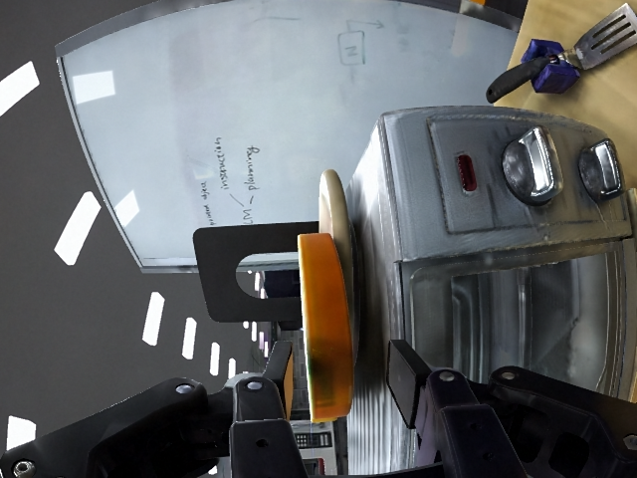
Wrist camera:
Q: Checking: how far is the black stand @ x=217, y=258 from my camera right now (centimetres)?
A: 28.6 cm
Q: Operator question: how far should I jog the arm left/right and up/down to center on the spatula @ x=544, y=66 (centimetres)?
A: 22.4 cm right, then 23.0 cm up
Q: Along the approach direction, how far is the toy bread slice past the fingertips (centimetres)?
A: 1.0 cm
Q: the move, not forward, that aims the claw at the black stand (centimetres)?
A: 11.8 cm left, then 3.1 cm up
